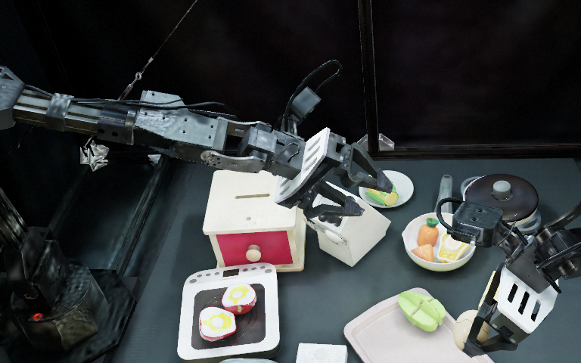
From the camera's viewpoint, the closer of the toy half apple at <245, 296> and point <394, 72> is the toy half apple at <245, 296>.
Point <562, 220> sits 68.5 cm from the camera.
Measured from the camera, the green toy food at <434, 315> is 95.9 cm away.
